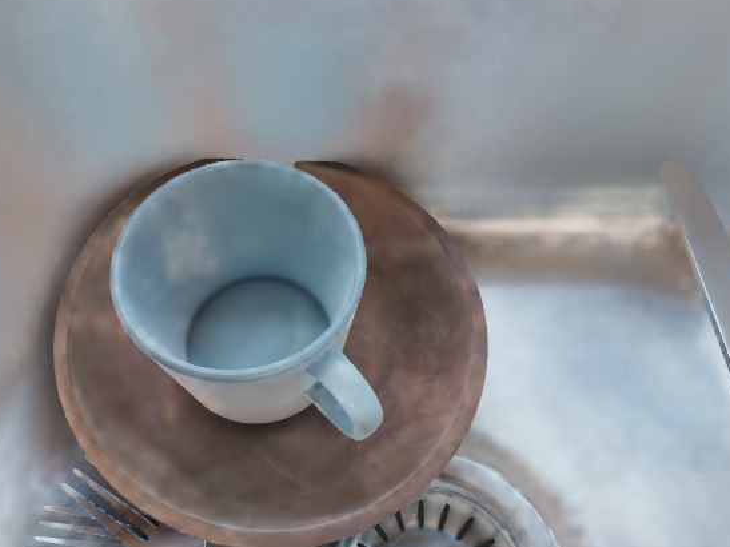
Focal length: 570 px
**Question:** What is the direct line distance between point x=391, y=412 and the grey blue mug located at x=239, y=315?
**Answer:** 0.087 meters

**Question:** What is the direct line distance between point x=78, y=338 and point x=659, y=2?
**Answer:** 0.272 meters

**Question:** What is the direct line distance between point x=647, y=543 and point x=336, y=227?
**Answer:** 0.184 meters

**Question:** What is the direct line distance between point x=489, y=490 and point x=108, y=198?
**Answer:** 0.227 meters

